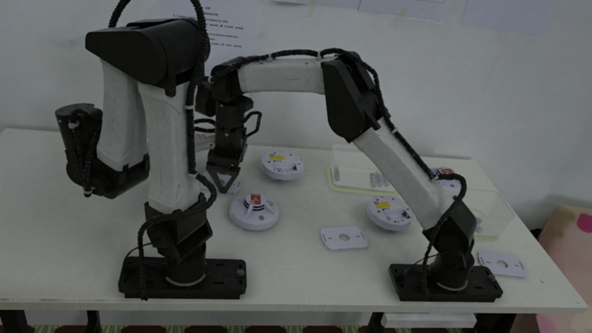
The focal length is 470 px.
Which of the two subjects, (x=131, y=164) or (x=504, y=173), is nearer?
(x=131, y=164)

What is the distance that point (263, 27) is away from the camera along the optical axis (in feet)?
3.460

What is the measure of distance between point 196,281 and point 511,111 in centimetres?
94.8

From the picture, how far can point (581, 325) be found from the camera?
54.83 inches

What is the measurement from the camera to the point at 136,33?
538mm

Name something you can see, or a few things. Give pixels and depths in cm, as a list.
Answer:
- pale green slab (356, 191): 108.1 cm
- pale lavender base plate (358, 238): 94.2 cm
- white smoke detector (283, 166): 107.0 cm

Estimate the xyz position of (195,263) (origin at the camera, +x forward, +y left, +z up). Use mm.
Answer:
(726, 155, -150)

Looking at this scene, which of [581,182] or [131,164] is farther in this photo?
[581,182]

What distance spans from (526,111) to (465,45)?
0.284 m

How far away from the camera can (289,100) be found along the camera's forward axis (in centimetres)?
116.4

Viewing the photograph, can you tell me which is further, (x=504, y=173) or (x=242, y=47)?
(x=504, y=173)

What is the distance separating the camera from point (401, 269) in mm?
857

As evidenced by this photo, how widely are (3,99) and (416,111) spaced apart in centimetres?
99.1

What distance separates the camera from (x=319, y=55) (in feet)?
2.568

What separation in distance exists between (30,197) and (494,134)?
1128 mm

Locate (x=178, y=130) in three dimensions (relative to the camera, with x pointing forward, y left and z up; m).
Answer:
(0.617, 0.153, 0.047)

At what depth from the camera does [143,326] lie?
5.125 ft

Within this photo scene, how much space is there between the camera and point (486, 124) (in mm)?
1271
